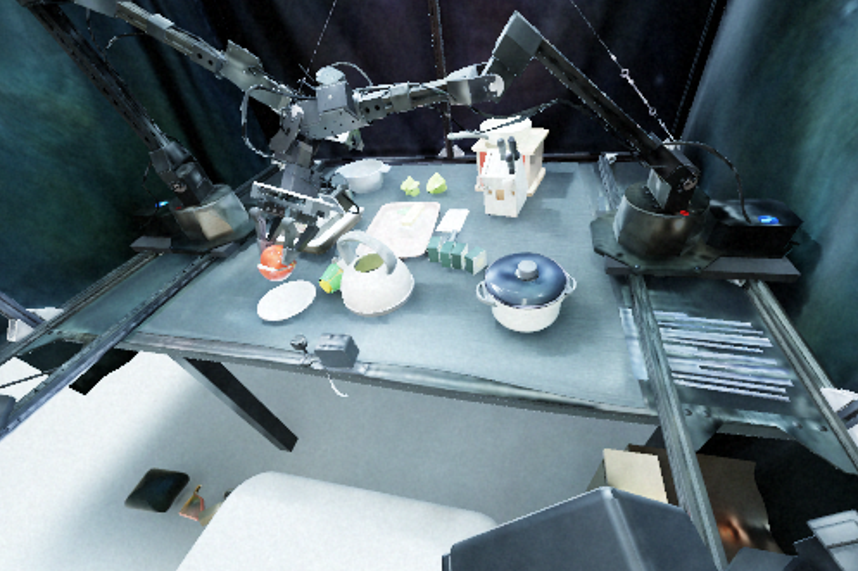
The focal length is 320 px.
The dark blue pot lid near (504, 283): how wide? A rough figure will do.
To grasp the dark blue pot lid near (504, 283), the gripper must open about 12cm.
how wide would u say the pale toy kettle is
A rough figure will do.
The pale toy kettle measures 10cm across.
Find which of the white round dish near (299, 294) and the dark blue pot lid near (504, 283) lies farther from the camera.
When the white round dish near (299, 294) and the dark blue pot lid near (504, 283) are compared by camera distance, the farther is the white round dish.
